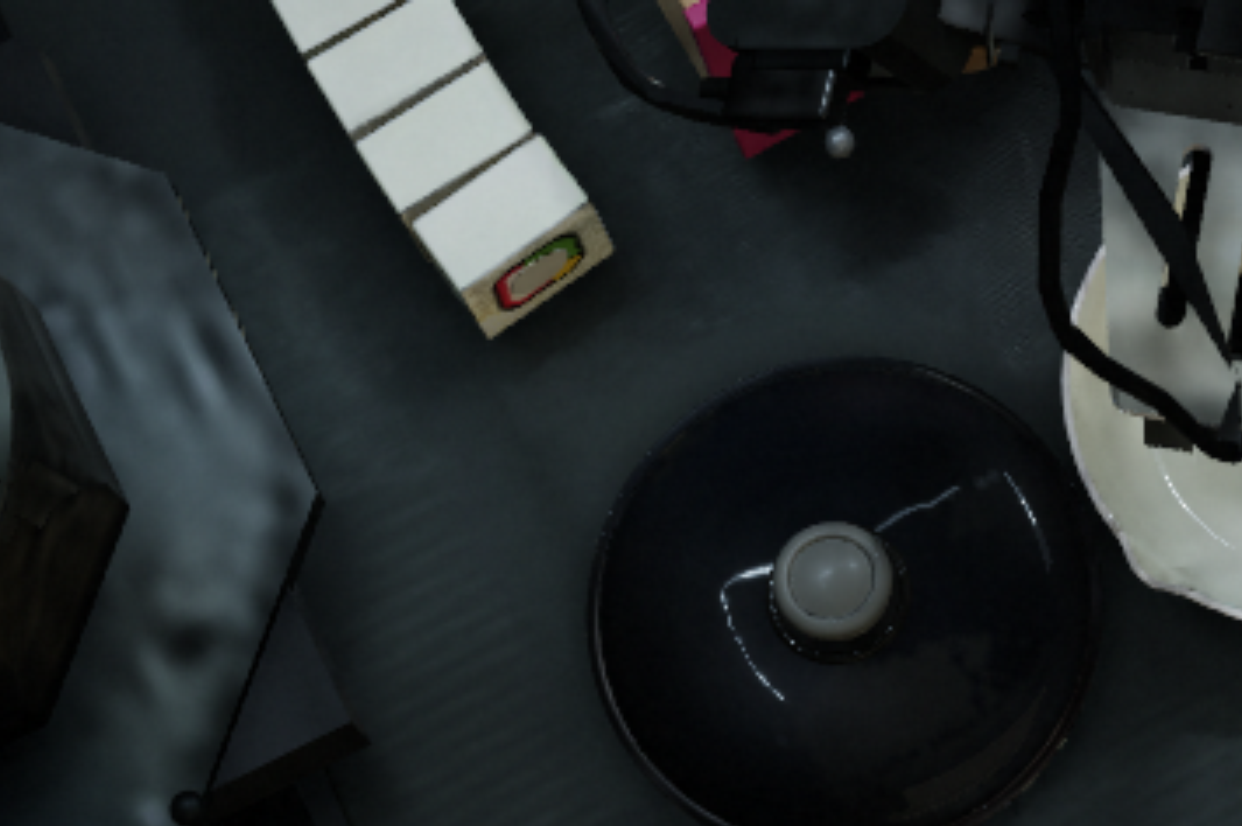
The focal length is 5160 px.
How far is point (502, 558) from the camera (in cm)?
119.0
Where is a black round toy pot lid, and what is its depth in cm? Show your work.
Position in the image: (809, 610)
Endpoints: (585, 610), (1102, 610)
Size in the image = 1102 - 585 = 517 px
Real size ≈ 11.8 cm
Distance from the camera = focal length * real size / size in the image = 5160 * 11.8 / 517 = 117.8 cm
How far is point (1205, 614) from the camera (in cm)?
117.5
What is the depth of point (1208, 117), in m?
1.006
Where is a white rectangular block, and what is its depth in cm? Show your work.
Position in the image: (428, 131)
Endpoints: (392, 203), (524, 117)
Size in the image = sqrt((524 - 392)^2 + (203 - 117)^2) = 158 px
Real size ≈ 3.6 cm
Distance from the camera = focal length * real size / size in the image = 5160 * 3.6 / 158 = 117.6 cm
